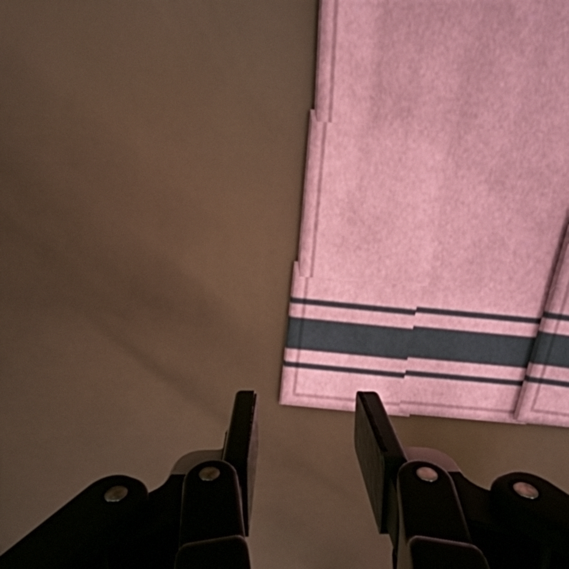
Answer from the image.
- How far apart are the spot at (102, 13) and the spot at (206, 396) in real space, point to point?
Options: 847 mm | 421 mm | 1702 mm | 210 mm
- 210 mm
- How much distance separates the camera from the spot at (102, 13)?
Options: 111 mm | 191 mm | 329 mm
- 191 mm
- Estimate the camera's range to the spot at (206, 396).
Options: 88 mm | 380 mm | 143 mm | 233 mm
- 233 mm
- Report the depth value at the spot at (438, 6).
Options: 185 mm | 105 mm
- 185 mm
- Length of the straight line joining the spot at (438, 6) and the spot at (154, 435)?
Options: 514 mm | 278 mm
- 278 mm
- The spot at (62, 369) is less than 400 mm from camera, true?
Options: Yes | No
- Yes
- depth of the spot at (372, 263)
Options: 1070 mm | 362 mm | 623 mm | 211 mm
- 211 mm
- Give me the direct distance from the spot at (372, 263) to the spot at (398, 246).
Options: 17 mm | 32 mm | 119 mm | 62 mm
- 17 mm
